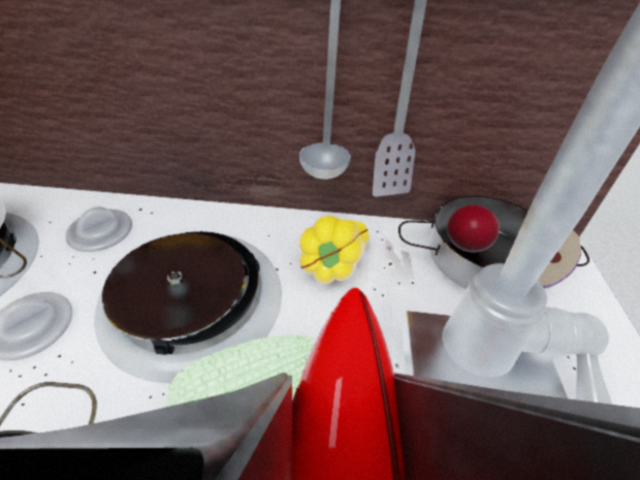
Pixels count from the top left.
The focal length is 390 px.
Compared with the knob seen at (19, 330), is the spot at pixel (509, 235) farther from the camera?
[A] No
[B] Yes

B

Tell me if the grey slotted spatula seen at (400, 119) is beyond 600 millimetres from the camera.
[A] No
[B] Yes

A

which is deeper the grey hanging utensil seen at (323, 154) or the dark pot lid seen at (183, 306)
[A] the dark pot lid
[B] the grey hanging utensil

B

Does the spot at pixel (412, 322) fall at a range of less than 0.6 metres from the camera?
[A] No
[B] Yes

B

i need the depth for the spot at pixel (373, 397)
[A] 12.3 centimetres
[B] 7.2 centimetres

B

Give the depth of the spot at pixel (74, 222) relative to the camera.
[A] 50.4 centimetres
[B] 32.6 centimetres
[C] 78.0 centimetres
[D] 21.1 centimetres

B

